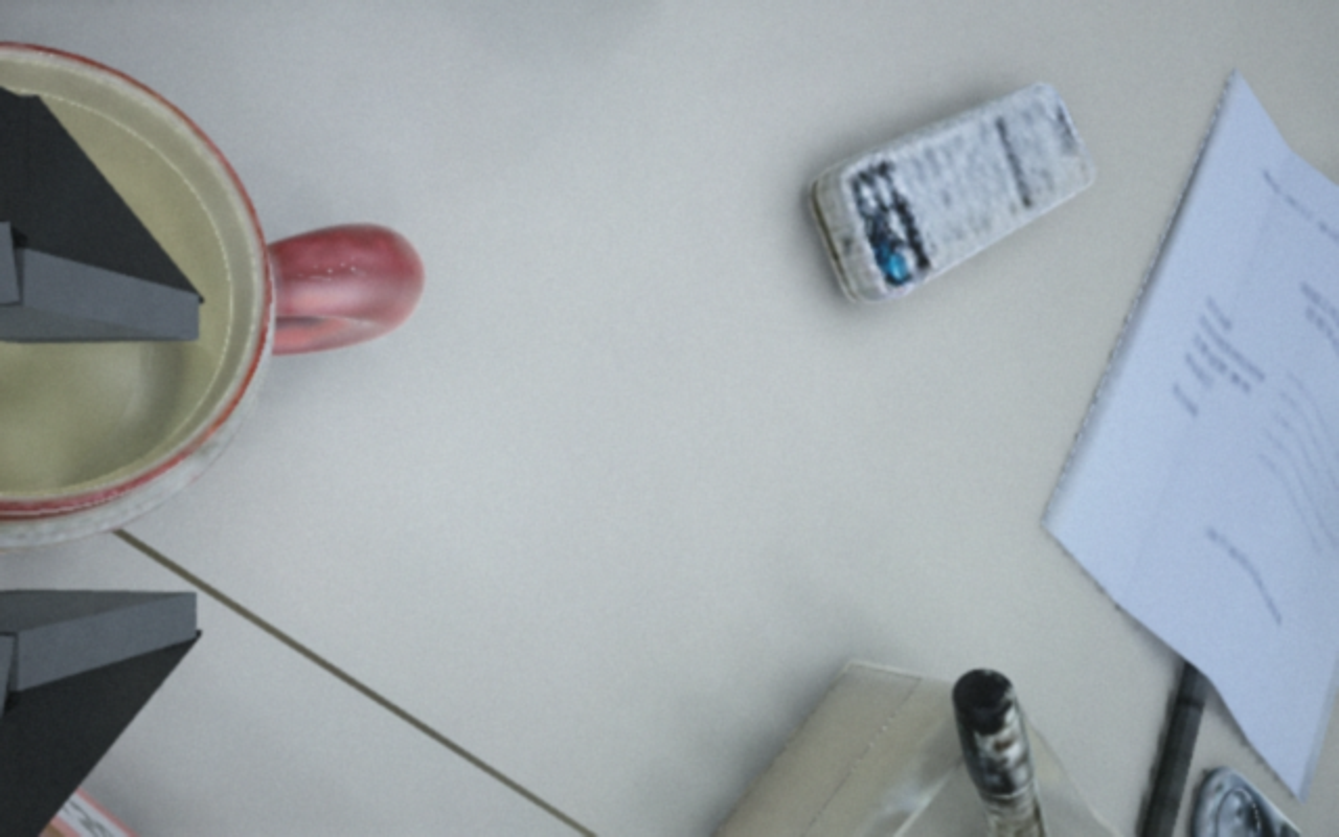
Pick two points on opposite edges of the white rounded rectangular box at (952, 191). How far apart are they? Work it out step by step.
True size: about 5.0 cm
Edge pixels: (924, 127), (979, 251)
Size in pixels = sqrt((979 - 924)^2 + (251 - 127)^2) = 136 px
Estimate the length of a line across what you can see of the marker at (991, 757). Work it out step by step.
True size: about 1.9 cm
Edge pixels: (964, 764), (1030, 748)
Size in pixels = sqrt((1030 - 964)^2 + (764 - 748)^2) = 68 px
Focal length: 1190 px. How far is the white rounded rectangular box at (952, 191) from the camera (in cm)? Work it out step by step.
Distance from the camera = focal length * true size / size in pixels = 1190 * 5.0 / 136 = 43.8 cm
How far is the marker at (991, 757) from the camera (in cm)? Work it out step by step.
Distance from the camera = focal length * true size / size in pixels = 1190 * 1.9 / 68 = 33.2 cm
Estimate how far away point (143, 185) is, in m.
0.261
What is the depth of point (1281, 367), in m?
0.578
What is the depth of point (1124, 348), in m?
0.522
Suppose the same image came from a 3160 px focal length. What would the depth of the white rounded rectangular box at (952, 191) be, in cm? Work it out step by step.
Distance from the camera = focal length * true size / size in pixels = 3160 * 5.0 / 136 = 116.2 cm
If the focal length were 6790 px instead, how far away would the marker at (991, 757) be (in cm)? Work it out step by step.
Distance from the camera = focal length * true size / size in pixels = 6790 * 1.9 / 68 = 189.7 cm
